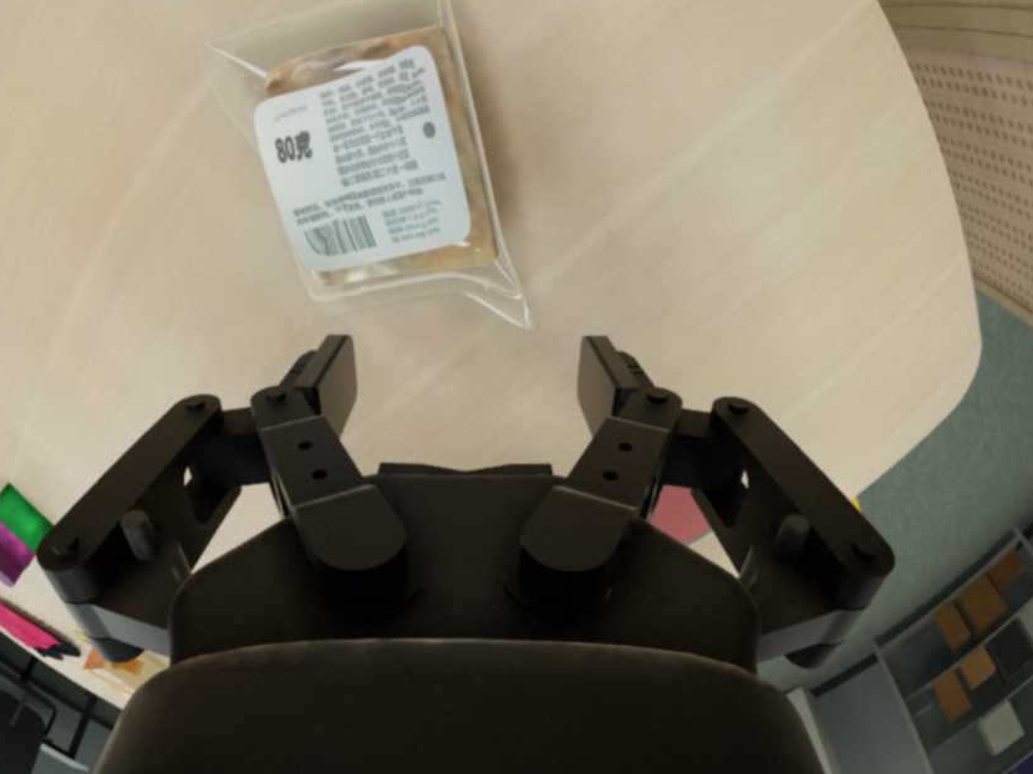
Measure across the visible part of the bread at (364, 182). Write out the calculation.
Physical size: about 7.6 cm
Edge pixels: (276, 205), (484, 151)
Size in pixels = sqrt((484 - 276)^2 + (205 - 151)^2) = 215 px
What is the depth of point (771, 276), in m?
0.24
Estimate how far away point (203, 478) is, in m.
0.10
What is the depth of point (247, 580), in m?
0.06
